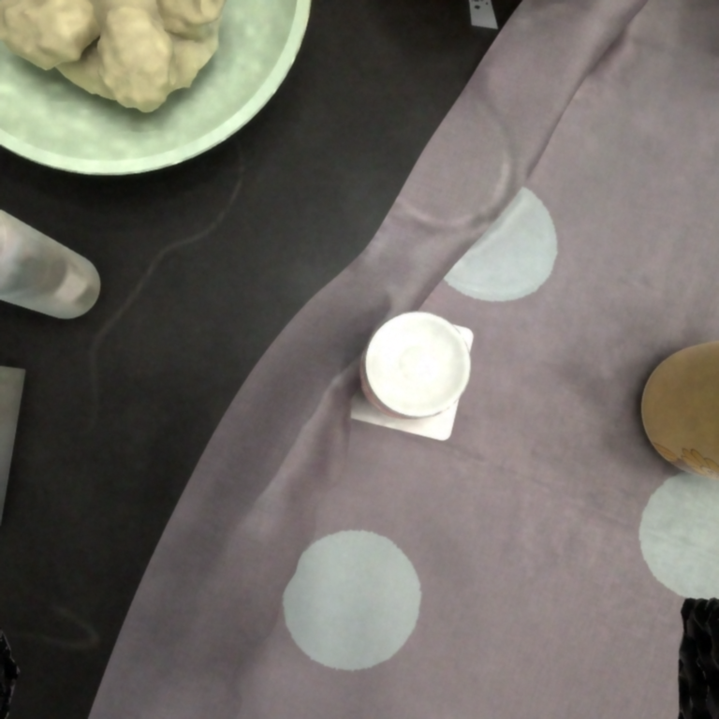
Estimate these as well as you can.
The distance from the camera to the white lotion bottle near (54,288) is 31 centimetres.
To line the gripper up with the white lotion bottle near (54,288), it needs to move 14 centimetres to the left.
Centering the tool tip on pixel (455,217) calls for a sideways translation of 6 centimetres to the right.
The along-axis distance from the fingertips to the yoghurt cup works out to 20 centimetres.
